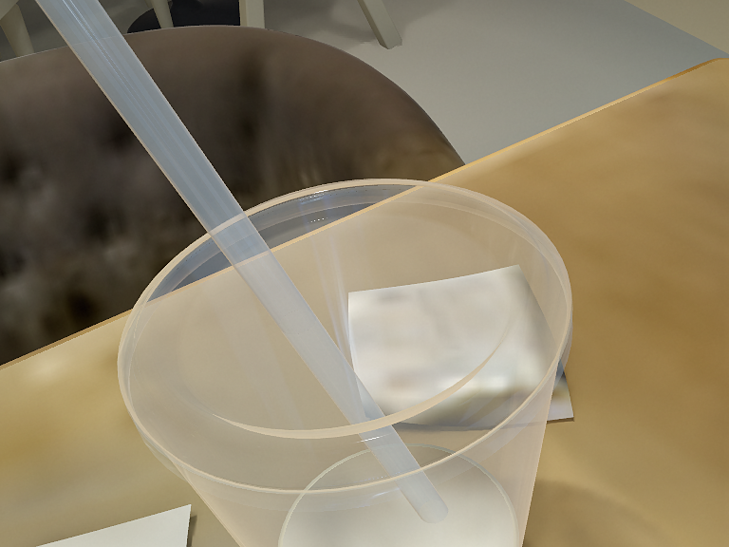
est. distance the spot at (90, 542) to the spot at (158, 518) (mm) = 22
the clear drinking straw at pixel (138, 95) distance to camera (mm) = 145
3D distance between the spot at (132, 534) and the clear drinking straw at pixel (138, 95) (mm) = 183
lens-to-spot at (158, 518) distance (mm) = 287
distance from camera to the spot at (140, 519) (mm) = 288
